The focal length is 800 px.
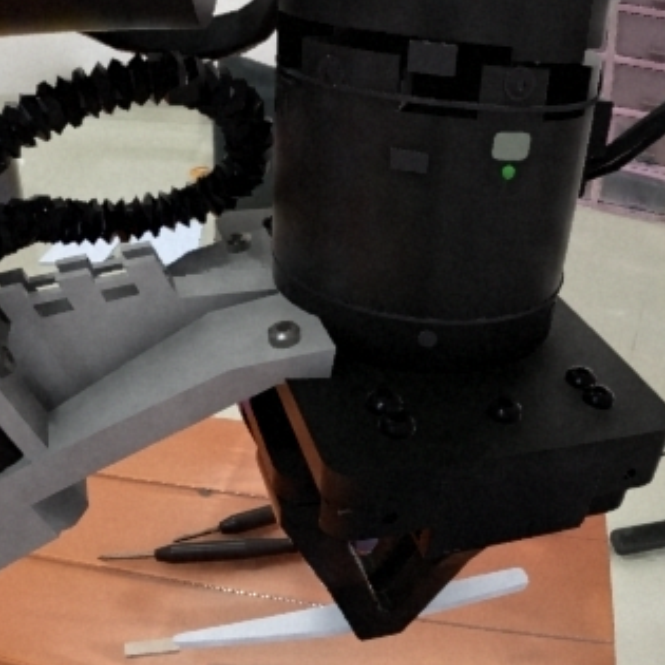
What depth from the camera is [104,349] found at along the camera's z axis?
0.14 metres

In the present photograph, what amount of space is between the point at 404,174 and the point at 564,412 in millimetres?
47

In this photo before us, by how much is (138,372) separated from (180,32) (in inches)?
2.92

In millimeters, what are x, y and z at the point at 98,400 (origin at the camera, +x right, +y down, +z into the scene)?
(-43, 12, 141)

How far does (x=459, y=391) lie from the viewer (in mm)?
133

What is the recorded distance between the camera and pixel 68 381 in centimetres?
14.4

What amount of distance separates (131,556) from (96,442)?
21.2cm

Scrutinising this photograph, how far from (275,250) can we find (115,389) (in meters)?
0.04

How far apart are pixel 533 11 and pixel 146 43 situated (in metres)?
0.08

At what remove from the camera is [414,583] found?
0.633ft

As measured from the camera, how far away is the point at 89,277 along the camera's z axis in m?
0.14

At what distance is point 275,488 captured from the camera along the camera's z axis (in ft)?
0.48

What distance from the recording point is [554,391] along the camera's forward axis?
0.444ft

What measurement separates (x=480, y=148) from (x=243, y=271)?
2.19 inches

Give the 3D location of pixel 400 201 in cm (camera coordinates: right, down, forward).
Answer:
(1.0, -2.0, 12.3)

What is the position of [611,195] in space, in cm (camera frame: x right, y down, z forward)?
(68.4, -34.8, 188.2)

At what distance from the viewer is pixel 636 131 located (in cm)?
14.7

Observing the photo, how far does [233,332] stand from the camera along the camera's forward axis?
0.457 ft
